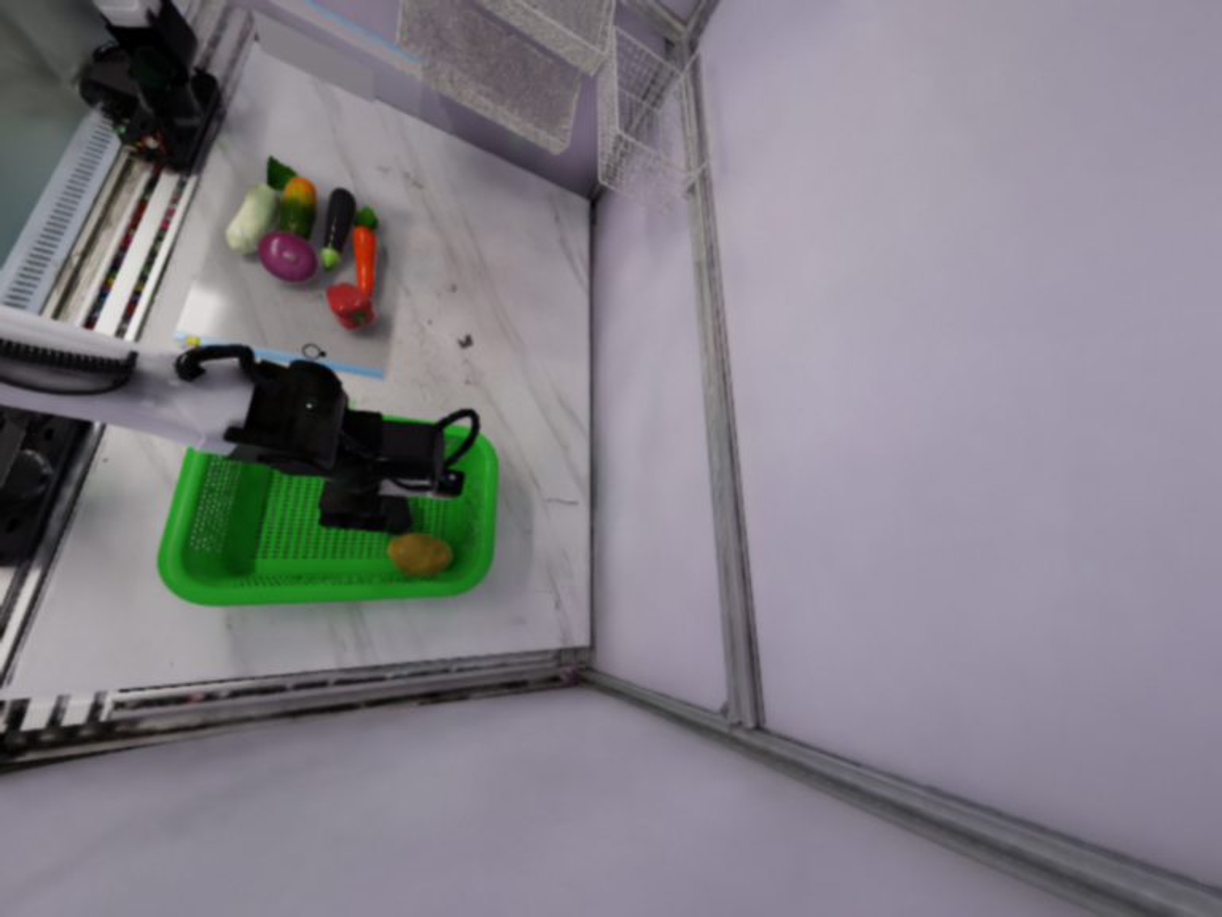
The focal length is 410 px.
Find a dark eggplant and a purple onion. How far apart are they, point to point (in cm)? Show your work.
Dark eggplant: at (344, 209), depth ≈ 71.5 cm
Purple onion: at (296, 258), depth ≈ 64.7 cm
Difference across the image ≈ 12.4 cm
Depth difference = 71.5 − 64.7 = 6.8 cm
Distance = √(difference across the image² + depth difference²) = √(12.4² + 6.8²) = 14.1 cm
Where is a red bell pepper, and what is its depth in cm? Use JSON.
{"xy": [352, 304], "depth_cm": 66.5}
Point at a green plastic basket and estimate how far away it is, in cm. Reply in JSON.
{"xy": [323, 580], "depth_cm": 55.4}
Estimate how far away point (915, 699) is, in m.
0.322
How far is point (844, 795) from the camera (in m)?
0.336
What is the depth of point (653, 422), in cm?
73.4
